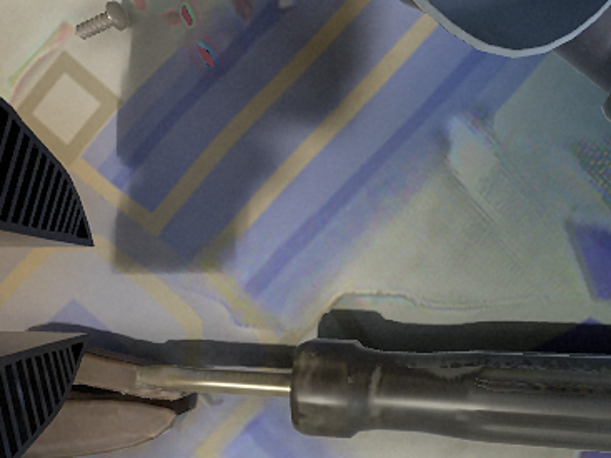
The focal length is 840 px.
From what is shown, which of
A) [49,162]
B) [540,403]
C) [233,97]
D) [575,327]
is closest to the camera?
[49,162]

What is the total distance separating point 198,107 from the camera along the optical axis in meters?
0.232

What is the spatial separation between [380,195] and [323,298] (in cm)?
3.1

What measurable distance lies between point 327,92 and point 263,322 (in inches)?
2.50

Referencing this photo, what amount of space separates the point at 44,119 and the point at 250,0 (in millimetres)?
67

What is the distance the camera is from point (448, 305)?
214 mm

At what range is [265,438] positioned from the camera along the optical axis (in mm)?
223

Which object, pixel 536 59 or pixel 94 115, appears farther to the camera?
pixel 94 115

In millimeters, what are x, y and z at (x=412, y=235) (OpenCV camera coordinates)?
(28, 2, 217)

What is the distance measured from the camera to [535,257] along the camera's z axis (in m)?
0.210

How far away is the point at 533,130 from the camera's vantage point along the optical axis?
0.212 meters

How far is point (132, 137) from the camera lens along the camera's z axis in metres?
0.235

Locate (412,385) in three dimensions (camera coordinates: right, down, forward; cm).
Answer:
(2.5, 3.6, 19.5)

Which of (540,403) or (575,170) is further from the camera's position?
(575,170)

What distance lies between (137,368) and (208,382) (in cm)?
2.0

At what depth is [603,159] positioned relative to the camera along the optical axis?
20.8 centimetres

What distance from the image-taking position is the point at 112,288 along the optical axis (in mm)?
234
